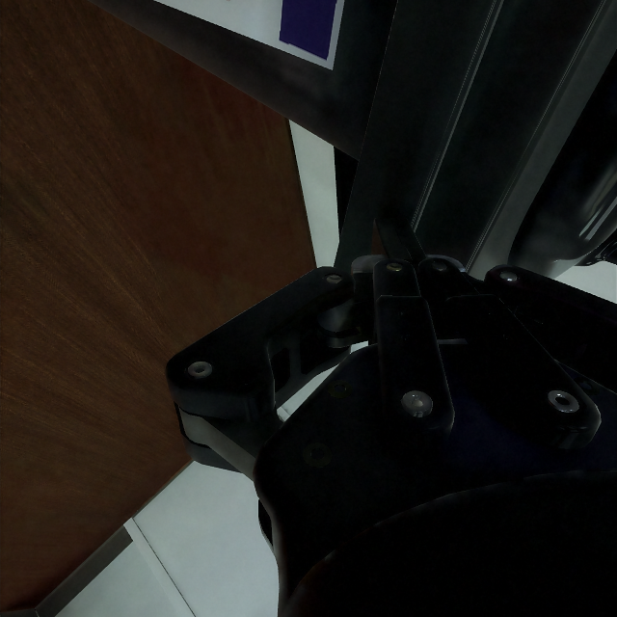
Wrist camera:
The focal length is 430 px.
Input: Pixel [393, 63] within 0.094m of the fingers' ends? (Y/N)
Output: Y.
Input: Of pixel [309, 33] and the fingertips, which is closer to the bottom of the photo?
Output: The fingertips.
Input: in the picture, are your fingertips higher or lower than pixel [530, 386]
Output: Higher.
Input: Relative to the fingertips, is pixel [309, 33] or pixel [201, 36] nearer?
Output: pixel [309, 33]
